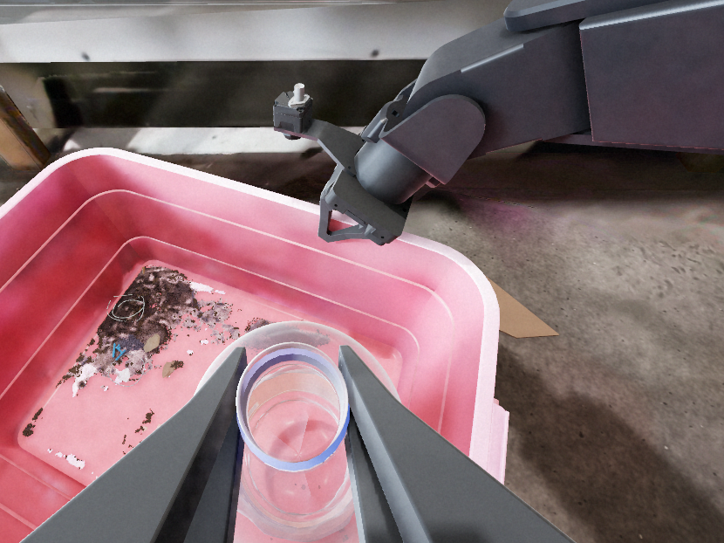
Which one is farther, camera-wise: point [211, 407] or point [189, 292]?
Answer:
point [189, 292]
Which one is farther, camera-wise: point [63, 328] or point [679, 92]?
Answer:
point [63, 328]
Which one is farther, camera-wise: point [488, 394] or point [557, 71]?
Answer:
point [488, 394]
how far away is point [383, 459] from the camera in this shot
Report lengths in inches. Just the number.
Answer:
2.6
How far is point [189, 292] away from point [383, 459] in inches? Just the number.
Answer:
20.2
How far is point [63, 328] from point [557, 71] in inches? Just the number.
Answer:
21.7
